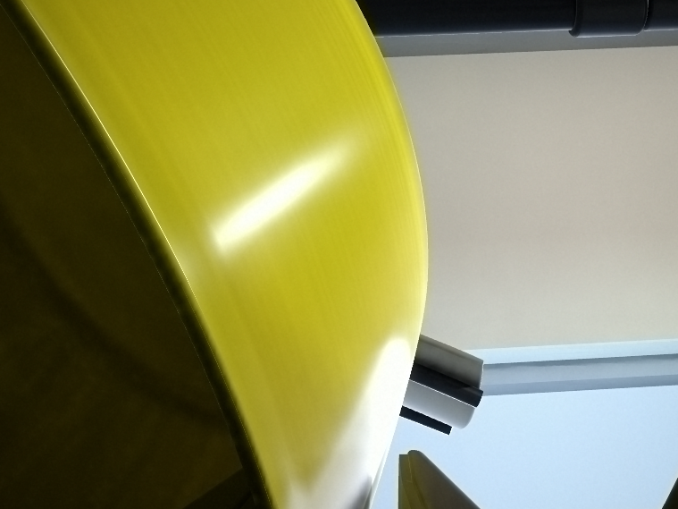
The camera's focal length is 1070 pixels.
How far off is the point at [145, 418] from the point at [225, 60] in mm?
132 mm.

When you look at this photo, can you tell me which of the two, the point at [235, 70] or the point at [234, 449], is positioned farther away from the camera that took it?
The point at [234, 449].

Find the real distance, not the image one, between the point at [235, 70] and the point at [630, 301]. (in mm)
2019 mm.

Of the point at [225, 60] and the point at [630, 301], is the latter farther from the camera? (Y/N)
Y.

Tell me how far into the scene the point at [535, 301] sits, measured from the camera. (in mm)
2042 mm.

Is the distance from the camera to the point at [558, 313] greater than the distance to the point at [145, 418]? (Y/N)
Y.

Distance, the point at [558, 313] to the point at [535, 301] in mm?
50 mm.

